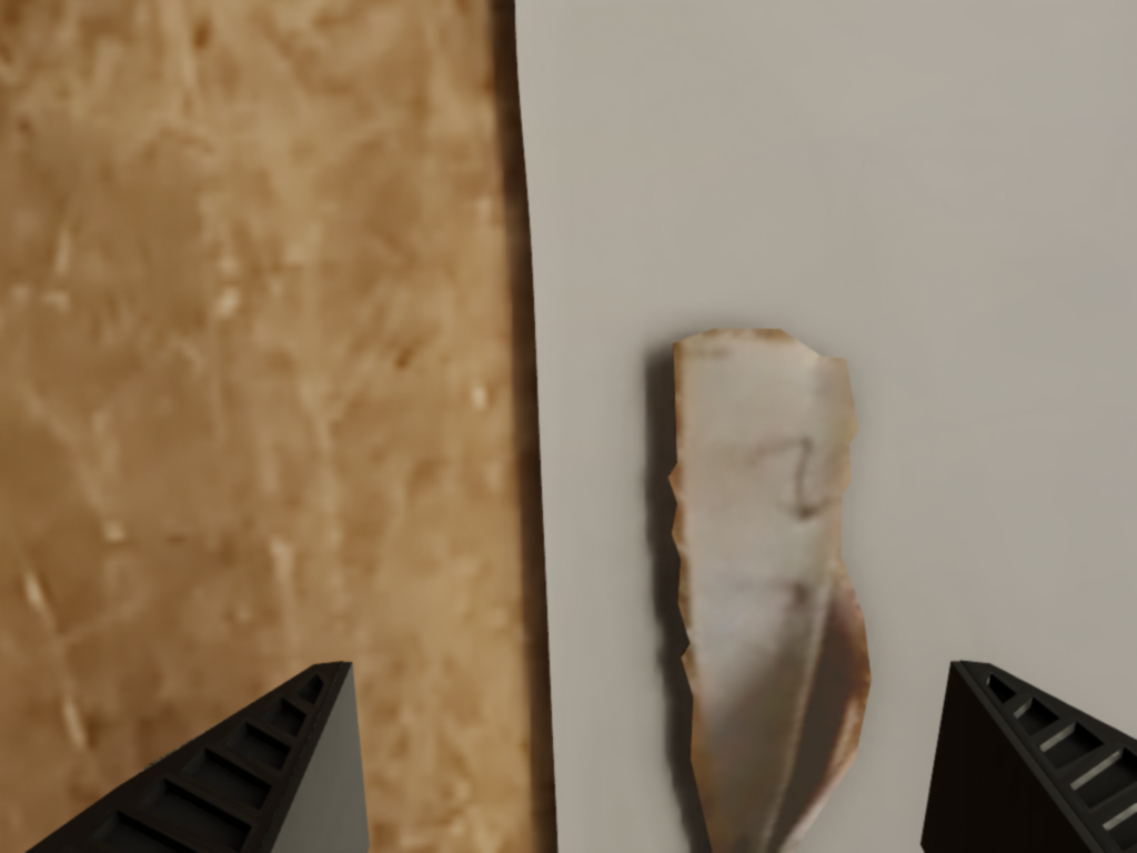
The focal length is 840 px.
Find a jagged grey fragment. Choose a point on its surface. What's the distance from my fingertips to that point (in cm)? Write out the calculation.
Where the fingertips would meet: at (643, 716), depth ≈ 11.0 cm
Jagged grey fragment: at (745, 640), depth ≈ 16.1 cm
Forward = object depth - fingertip depth = 16.1 - 11.0 = 5.1 cm
Right of the fingertips ≈ 2.4 cm
Down from the fingertips ≈ 0.3 cm
Distance = sqrt(forward^2 + right^2 + down^2) = sqrt(5.1^2 + 2.4^2 + 0.3^2) = 5.6 cm
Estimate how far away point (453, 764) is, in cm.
16.9
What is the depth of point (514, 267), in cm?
16.3
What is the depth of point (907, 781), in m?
0.167
